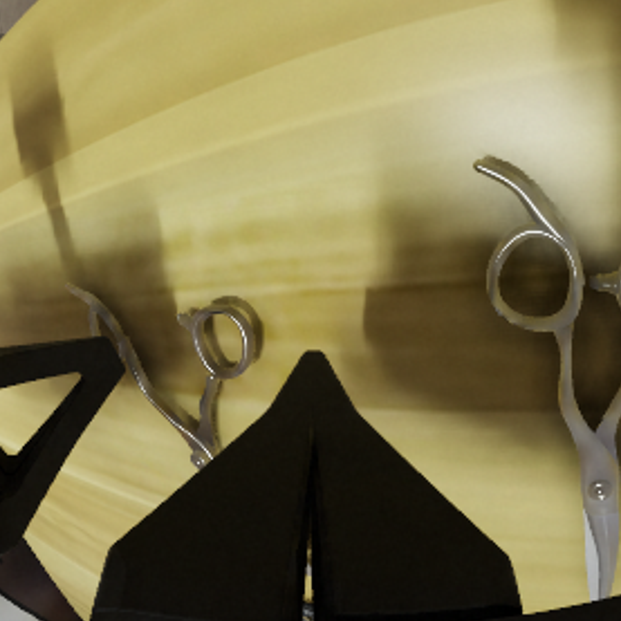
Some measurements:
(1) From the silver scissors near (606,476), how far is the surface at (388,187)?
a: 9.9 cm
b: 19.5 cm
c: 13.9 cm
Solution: a
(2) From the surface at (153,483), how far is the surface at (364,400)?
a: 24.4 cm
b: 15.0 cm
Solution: b
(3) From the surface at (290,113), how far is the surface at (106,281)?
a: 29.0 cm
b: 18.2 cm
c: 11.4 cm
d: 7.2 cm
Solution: c
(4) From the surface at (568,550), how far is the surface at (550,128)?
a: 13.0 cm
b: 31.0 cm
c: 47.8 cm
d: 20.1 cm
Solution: a
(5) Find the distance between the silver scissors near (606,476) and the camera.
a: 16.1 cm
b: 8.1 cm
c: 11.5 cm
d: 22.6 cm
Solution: c
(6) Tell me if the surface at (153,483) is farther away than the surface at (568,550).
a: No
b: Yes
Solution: b
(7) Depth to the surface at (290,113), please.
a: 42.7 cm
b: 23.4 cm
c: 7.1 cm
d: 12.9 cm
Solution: d
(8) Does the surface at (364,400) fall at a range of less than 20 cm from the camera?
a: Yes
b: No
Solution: a
